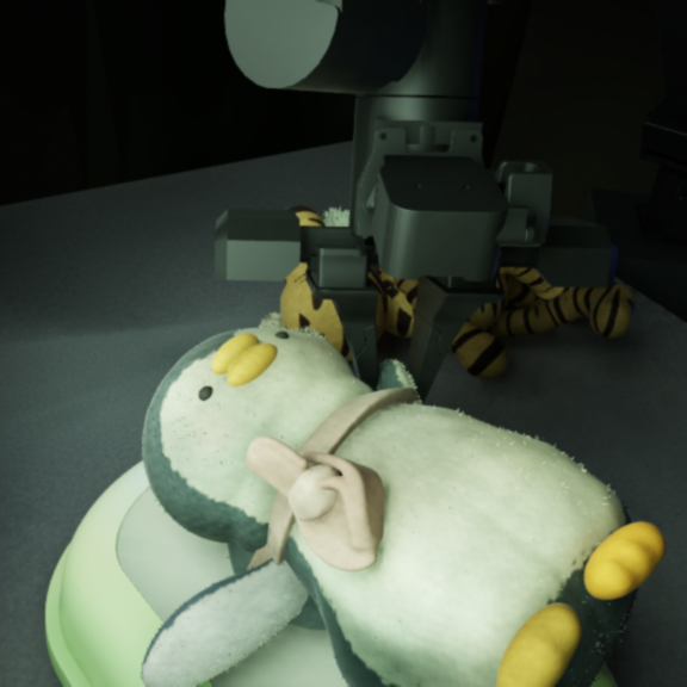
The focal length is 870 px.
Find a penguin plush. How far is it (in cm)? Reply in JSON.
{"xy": [319, 546], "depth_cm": 31.3}
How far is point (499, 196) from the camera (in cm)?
35.2
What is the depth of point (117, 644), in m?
0.394
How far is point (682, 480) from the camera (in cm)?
55.3
